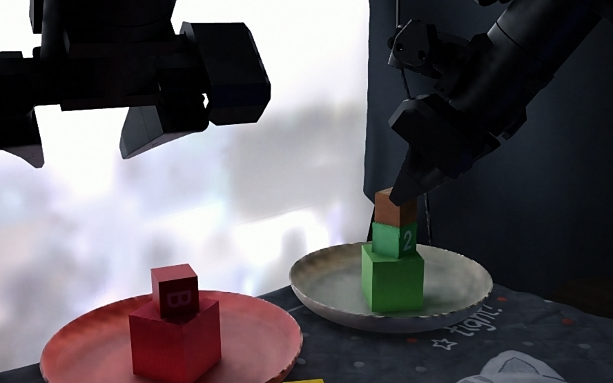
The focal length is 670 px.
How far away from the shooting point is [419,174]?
1.692ft

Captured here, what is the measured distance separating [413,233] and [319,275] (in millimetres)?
123

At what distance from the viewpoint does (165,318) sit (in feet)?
1.627

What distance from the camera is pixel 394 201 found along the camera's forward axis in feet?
1.778

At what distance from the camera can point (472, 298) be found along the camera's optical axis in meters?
0.644

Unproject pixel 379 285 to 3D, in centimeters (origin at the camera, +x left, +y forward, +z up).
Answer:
(-6.8, 61.8, -8.7)

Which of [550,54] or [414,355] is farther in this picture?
[414,355]

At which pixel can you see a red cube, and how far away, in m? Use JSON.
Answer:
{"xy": [179, 354], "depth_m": 0.492}

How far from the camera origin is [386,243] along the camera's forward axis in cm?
62.3

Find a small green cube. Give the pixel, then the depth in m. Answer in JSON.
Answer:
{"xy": [390, 240], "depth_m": 0.619}

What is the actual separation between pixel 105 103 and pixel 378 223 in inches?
13.56

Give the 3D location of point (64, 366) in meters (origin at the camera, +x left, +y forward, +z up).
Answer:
(0.187, 0.516, -0.136)

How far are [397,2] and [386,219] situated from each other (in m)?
0.285

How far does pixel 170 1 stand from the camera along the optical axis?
293 mm

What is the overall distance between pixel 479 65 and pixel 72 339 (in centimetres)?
38.7

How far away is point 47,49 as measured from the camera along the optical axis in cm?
31.7

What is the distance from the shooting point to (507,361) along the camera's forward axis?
0.532 m

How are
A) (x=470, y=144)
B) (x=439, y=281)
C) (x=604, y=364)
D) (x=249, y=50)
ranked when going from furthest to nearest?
(x=439, y=281)
(x=604, y=364)
(x=470, y=144)
(x=249, y=50)

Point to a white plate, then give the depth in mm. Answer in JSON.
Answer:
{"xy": [339, 272], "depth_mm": 716}

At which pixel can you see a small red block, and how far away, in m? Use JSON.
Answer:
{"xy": [172, 296], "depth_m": 0.495}

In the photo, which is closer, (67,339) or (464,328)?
(67,339)
